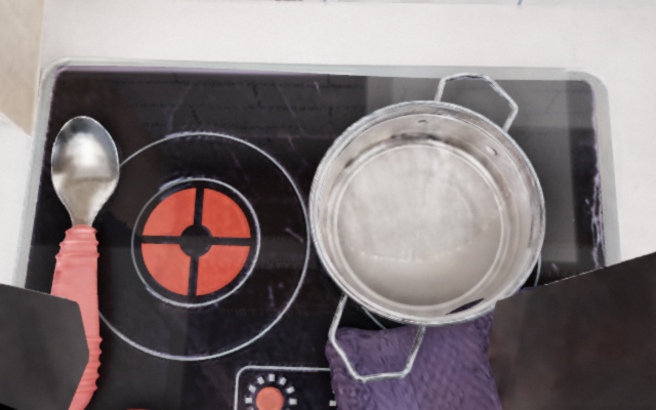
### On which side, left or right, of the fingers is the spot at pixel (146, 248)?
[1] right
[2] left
[2]

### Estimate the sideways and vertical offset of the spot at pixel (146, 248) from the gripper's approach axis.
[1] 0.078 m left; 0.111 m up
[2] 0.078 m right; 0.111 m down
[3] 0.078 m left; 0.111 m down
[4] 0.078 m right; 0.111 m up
[3]

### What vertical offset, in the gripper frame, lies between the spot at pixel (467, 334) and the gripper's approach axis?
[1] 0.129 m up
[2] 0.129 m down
[2]

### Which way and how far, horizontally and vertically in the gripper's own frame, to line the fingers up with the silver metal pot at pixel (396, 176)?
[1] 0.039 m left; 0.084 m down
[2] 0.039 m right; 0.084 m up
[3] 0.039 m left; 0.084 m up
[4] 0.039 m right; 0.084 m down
[4]

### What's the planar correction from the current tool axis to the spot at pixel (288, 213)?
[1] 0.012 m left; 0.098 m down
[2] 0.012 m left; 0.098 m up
[1]

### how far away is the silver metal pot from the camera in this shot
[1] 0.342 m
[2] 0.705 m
[1]

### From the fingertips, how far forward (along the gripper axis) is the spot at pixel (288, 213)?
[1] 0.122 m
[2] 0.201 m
[2]

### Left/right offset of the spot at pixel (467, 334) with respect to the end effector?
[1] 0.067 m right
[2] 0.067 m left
[1]

